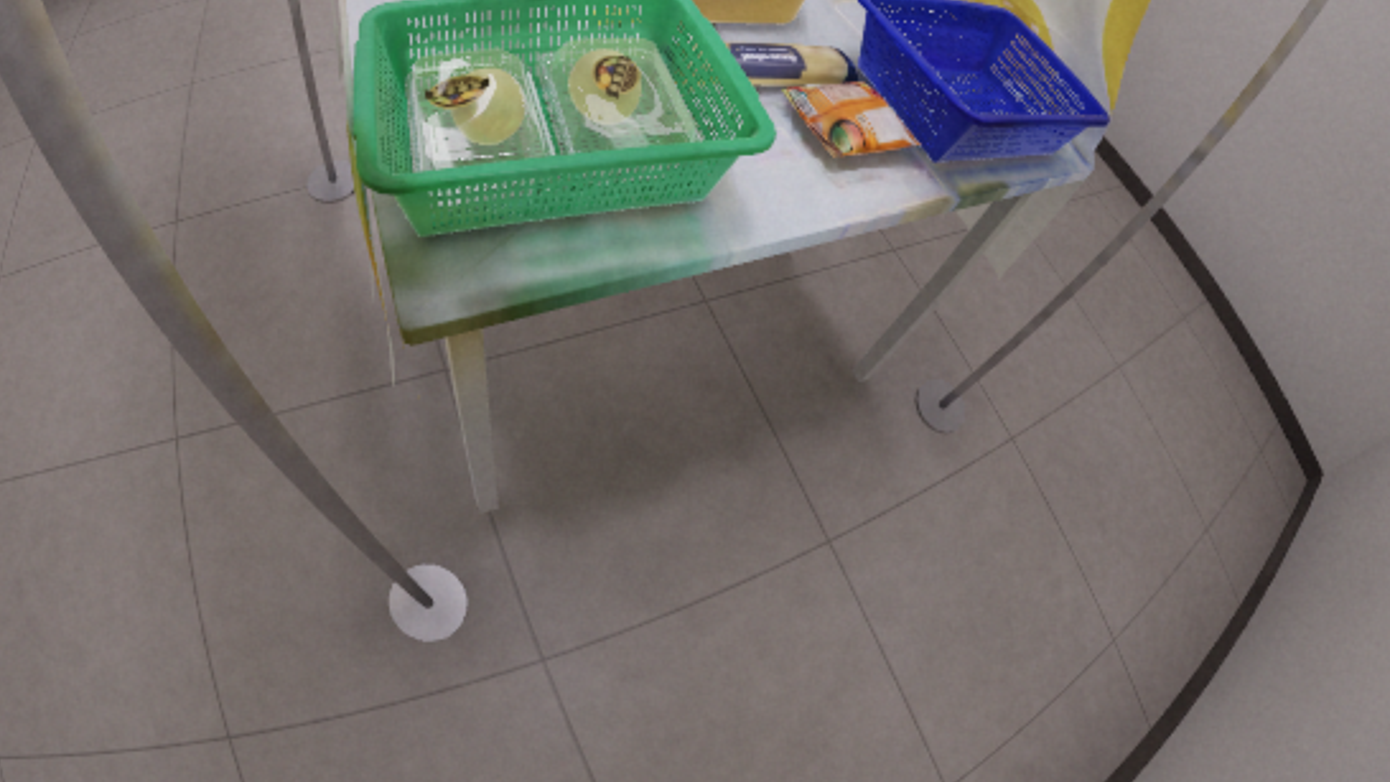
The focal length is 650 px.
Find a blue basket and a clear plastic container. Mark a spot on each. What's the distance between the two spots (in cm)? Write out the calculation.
Blue basket: pixel (933, 54), depth ≈ 85.2 cm
Clear plastic container: pixel (640, 120), depth ≈ 56.6 cm
Gap in the image plane ≈ 48.5 cm
Depth gap = 85.2 - 56.6 = 28.6 cm
Total distance = sqrt(gap in the image plane^2 + depth gap^2) = sqrt(48.5^2 + 28.6^2) = 56.3 cm
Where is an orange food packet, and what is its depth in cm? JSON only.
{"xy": [843, 115], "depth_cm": 69.3}
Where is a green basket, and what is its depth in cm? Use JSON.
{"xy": [375, 52], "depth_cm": 53.1}
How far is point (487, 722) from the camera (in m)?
0.93
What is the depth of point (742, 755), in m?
0.95
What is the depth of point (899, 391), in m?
1.43
